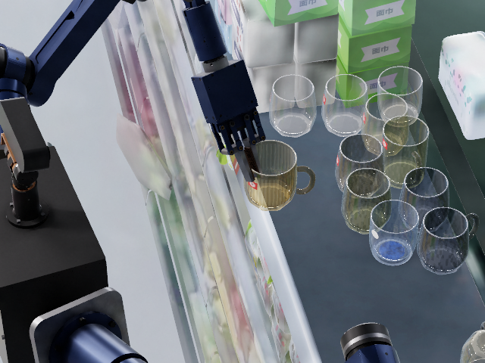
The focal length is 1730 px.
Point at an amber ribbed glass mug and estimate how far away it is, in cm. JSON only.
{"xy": [270, 189], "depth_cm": 284.5}
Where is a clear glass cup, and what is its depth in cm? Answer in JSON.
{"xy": [292, 112], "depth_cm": 308.4}
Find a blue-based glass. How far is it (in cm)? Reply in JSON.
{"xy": [386, 243], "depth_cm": 286.1}
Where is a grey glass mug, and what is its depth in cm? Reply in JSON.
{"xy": [449, 240], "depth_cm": 282.8}
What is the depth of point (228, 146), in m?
2.805
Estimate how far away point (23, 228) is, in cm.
283.0
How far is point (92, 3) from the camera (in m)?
3.107
